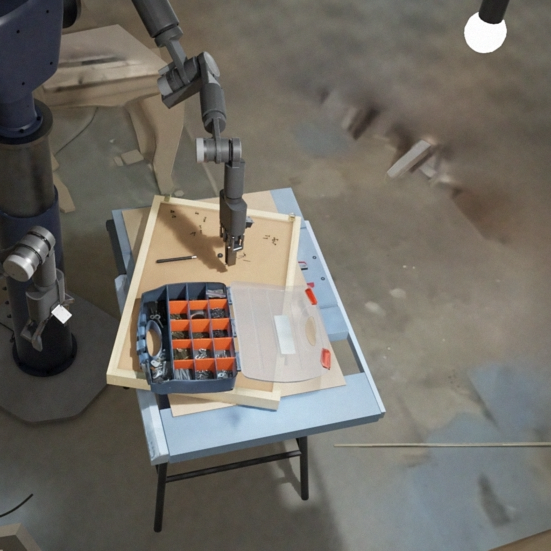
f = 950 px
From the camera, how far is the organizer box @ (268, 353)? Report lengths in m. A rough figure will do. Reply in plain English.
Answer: Estimated at 2.3 m.
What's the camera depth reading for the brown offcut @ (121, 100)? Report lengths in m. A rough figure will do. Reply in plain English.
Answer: The brown offcut @ (121, 100) sits about 3.3 m away.
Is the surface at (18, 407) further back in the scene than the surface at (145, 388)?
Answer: Yes
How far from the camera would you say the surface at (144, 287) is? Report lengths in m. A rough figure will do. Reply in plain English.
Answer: Roughly 2.4 m.
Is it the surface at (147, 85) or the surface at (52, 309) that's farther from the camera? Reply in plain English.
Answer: Looks like the surface at (147, 85).
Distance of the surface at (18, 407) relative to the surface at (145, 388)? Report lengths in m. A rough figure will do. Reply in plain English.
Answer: Roughly 1.0 m.
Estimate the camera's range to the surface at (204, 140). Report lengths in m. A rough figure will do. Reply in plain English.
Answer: Maybe 2.1 m.
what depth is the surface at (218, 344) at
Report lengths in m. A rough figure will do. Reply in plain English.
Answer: About 2.3 m from the camera.
